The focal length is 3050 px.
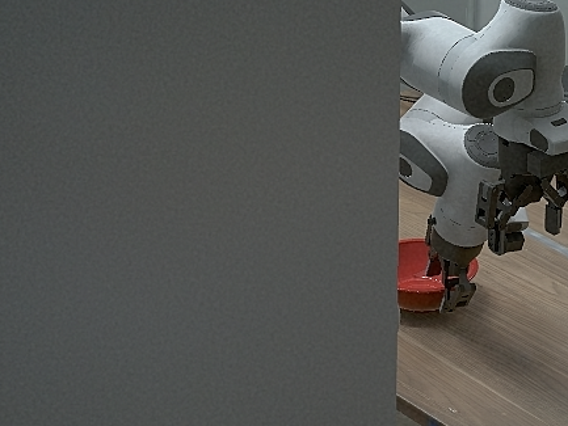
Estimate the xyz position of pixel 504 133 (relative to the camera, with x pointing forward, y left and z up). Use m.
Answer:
(3.801, -0.275, 0.100)

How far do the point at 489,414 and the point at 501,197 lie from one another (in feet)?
1.29

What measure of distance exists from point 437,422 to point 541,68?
60.2 centimetres

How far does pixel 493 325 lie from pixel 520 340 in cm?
5.5

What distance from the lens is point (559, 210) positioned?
3.91 meters

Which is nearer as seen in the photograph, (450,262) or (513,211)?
(513,211)

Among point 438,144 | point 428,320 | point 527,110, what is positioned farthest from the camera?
point 428,320

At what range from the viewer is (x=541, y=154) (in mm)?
3768

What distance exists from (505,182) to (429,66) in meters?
0.20

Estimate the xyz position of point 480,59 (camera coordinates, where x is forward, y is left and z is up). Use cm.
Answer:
(368.8, -23.8, 18.6)

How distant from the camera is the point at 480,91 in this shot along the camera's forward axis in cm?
369.0

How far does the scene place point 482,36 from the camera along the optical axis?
371.8 cm

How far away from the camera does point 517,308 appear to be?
14.422ft

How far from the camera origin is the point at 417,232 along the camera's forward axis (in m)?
4.61

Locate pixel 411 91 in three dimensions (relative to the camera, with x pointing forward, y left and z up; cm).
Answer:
(507.0, -21.2, 20.3)

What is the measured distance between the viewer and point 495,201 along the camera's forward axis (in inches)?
150.67

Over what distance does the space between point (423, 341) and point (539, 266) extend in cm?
28.9

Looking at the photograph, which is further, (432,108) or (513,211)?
(432,108)

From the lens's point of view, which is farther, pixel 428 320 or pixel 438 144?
pixel 428 320

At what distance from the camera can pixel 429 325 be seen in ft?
14.28

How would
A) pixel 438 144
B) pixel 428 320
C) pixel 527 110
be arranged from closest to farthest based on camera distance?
pixel 527 110
pixel 438 144
pixel 428 320

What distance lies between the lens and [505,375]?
166.29 inches

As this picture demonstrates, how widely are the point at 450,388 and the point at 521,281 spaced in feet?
1.10
